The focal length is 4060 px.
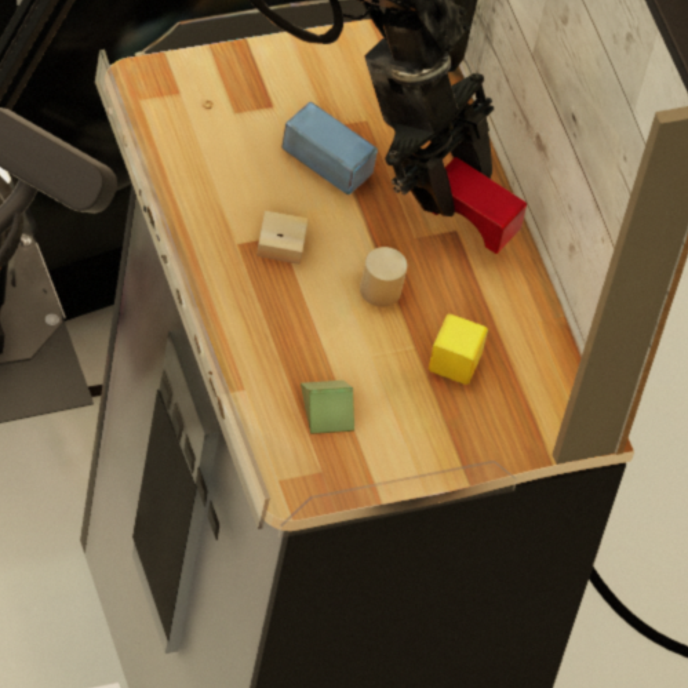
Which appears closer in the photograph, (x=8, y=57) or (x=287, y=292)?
(x=8, y=57)

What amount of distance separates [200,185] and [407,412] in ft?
0.733

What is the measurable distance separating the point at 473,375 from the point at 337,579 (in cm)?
16.1

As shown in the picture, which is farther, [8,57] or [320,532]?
[320,532]

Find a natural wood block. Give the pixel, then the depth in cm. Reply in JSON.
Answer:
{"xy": [273, 244], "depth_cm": 269.4}

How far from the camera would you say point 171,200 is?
272.3 cm

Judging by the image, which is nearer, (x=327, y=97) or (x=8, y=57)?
(x=8, y=57)

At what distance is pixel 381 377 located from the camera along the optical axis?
8.726 feet

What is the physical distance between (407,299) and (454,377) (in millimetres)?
71

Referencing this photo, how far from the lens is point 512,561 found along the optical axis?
107.00 inches

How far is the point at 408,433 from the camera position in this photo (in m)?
2.636

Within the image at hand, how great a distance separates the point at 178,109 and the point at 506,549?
0.377 m

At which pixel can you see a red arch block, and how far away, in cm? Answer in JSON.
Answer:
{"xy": [480, 193], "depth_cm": 269.5}

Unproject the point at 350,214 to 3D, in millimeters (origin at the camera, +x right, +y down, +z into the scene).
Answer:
(5, -87, 2736)

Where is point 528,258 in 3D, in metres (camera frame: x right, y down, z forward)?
(0.125, -0.058, 2.734)

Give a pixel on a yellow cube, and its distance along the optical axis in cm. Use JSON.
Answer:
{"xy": [454, 356], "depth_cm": 264.5}

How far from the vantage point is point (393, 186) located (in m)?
2.755

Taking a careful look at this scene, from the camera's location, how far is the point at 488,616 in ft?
9.088

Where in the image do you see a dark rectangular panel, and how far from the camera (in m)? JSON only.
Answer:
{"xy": [188, 481], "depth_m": 2.778}

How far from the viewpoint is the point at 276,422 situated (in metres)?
2.627

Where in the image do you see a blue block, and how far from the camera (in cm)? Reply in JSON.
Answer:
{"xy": [339, 146], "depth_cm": 273.3}

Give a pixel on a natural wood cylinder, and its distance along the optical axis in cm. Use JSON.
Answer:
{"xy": [388, 279], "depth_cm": 267.0}

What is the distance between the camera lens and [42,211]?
3.179 meters
